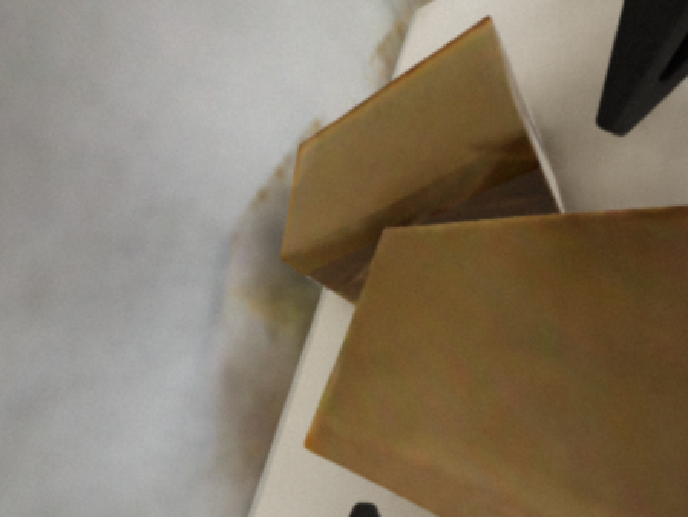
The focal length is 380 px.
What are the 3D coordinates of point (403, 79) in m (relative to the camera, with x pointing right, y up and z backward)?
(0.039, 0.105, -0.233)

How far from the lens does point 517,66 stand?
0.985 ft

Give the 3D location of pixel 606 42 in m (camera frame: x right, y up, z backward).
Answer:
(0.180, 0.144, -0.253)

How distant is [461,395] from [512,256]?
4.9 centimetres

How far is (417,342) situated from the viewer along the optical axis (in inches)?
5.28

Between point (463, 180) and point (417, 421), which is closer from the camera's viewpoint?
point (417, 421)

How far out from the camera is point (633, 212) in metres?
0.105

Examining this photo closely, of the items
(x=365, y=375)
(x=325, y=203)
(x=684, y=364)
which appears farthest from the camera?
(x=325, y=203)

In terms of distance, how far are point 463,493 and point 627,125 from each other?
11.5cm

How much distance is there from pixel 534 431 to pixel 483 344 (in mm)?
30

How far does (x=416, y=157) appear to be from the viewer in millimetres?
189

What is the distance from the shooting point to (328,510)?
218mm

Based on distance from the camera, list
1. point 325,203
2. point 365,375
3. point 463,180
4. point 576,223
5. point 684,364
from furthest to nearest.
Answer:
point 325,203 → point 463,180 → point 365,375 → point 576,223 → point 684,364

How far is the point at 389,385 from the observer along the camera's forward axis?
0.435 ft

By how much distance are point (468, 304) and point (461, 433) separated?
42 millimetres

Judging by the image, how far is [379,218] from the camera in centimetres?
19.2

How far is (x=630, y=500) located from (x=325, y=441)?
0.317 feet

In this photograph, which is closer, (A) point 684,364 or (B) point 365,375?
(A) point 684,364

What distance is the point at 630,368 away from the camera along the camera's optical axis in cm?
8.7

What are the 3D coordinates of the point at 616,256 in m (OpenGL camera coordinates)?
(0.080, 0.000, -0.102)

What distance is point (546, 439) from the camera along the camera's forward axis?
9.2 centimetres

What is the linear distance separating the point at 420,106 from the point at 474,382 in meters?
0.152
